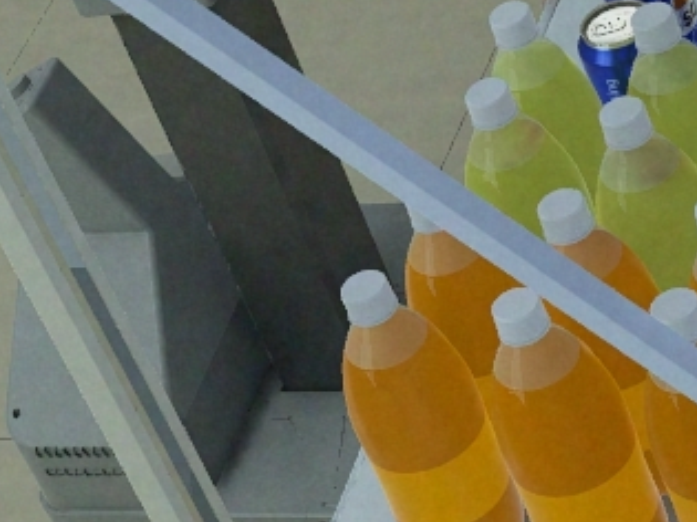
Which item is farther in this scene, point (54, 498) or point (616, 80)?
point (54, 498)

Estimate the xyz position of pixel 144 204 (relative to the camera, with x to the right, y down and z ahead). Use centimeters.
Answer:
(-22.2, -6.2, 322.0)

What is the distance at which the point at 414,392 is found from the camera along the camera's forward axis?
1860mm

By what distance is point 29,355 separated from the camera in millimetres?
3242

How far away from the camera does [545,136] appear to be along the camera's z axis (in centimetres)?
197.8

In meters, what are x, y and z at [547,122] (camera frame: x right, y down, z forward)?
(0.137, -0.095, 2.031)

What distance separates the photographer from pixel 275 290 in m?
3.195

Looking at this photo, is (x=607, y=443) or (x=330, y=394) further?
(x=330, y=394)

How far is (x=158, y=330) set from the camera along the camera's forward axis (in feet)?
10.436

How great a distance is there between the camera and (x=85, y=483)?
3.229m

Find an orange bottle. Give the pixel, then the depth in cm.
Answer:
(425,385), 186.2 cm

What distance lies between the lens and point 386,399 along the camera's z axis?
1.862 m

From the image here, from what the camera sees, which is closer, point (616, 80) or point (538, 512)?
point (538, 512)

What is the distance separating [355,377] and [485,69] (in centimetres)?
223.3

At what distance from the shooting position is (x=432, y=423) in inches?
73.68

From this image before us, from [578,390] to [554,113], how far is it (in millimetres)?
290

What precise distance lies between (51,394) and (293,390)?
275mm

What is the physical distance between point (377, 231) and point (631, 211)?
1565mm
